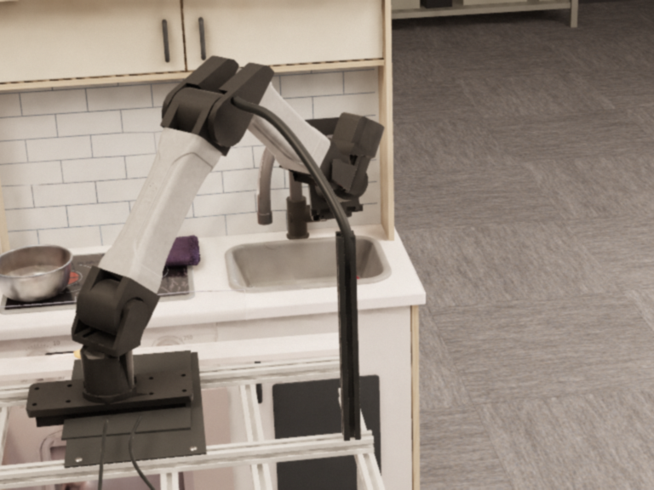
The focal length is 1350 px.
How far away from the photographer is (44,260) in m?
2.028

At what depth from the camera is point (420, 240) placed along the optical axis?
3783 millimetres

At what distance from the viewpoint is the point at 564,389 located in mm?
2971

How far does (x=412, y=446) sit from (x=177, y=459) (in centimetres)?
59.4

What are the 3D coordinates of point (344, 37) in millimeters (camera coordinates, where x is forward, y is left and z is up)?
(2008, -26, 309)

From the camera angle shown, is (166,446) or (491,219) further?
(491,219)

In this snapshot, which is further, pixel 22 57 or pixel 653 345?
pixel 653 345

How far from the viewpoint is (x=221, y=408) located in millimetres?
1980

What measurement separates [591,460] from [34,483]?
1.457 metres

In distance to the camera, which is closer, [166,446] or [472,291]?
[166,446]

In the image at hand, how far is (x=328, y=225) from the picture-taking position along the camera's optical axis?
218.8 cm

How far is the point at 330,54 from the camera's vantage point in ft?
6.610

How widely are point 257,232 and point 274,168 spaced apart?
113 millimetres

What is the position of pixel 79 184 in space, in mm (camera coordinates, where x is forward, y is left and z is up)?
(2108, 387, 95)

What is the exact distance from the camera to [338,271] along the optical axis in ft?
4.880

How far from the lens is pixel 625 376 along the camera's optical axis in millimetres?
3016

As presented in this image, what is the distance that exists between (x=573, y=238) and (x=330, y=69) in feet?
5.978
